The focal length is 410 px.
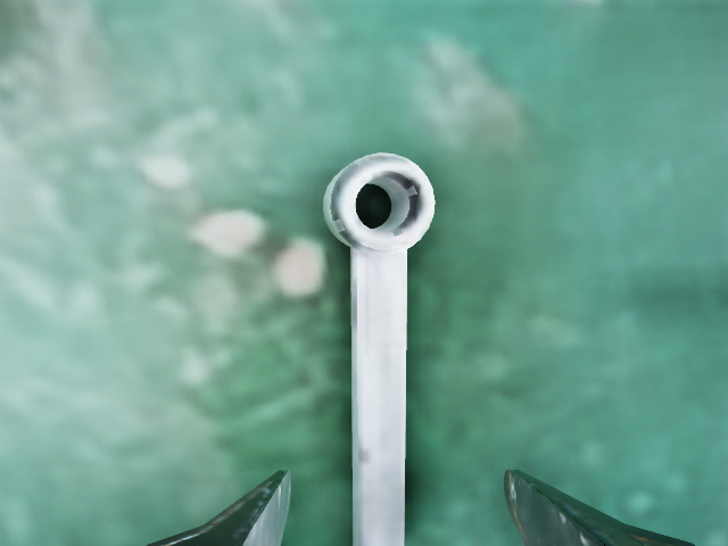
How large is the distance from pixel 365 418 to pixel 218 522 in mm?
34

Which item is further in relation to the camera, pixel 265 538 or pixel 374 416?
pixel 374 416

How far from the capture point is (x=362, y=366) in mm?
84

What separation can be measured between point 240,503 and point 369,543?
0.037m

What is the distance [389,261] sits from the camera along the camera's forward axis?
0.266 feet

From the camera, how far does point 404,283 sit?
0.269ft

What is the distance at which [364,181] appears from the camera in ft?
0.250

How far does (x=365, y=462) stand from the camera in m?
0.086

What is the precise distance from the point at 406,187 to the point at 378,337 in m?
0.030

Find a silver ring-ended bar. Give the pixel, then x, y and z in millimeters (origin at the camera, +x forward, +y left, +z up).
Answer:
(387,477), at (86, -5, -42)

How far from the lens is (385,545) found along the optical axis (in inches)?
3.45

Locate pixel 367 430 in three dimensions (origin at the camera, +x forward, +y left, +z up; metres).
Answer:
(0.085, -0.001, -0.032)

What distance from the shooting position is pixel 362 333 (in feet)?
0.272

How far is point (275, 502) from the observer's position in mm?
71

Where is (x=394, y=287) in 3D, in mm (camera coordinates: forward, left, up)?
(82, -6, -3)

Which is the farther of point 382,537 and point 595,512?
point 382,537

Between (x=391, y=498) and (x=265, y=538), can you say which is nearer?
(x=265, y=538)
